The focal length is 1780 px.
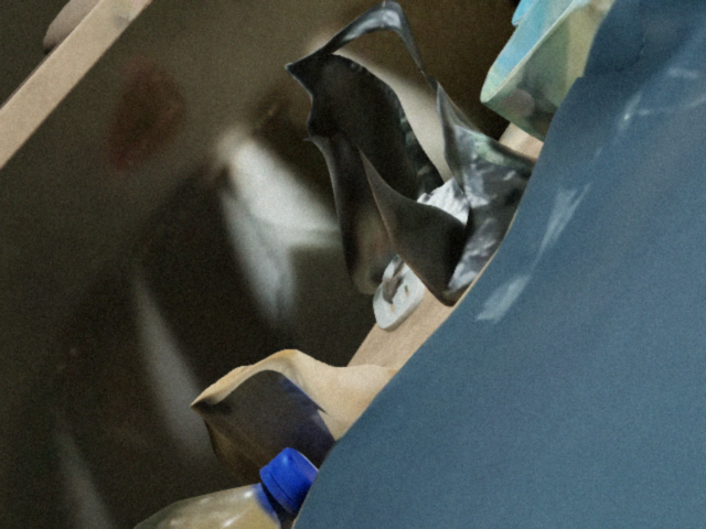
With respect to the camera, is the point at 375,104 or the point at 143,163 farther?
the point at 143,163

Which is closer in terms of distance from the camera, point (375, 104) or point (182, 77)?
point (375, 104)

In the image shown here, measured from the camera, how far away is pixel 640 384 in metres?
0.707

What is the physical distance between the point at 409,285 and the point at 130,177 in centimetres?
21.9

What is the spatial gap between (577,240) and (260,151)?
362 mm

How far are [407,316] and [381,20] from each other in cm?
17.1

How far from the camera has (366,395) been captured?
2.930ft

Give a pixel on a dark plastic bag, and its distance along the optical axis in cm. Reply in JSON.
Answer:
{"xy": [350, 120], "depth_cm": 106.3}

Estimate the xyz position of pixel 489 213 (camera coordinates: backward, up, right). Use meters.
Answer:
(-0.966, 0.028, 0.074)

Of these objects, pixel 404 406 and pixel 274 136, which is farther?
pixel 274 136

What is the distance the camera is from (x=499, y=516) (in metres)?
0.721

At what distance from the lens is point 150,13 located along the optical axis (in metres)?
1.181

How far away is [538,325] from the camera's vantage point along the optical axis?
0.842 m

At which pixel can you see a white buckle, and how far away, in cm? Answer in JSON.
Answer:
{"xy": [392, 290], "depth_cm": 103.4}

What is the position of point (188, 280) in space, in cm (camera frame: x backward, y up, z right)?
(-114.7, -1.0, -10.6)

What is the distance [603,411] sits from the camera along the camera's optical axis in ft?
2.345

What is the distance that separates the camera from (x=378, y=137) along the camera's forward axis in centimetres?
108.0

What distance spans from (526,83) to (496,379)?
190 millimetres

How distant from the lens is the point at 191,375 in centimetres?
113.2
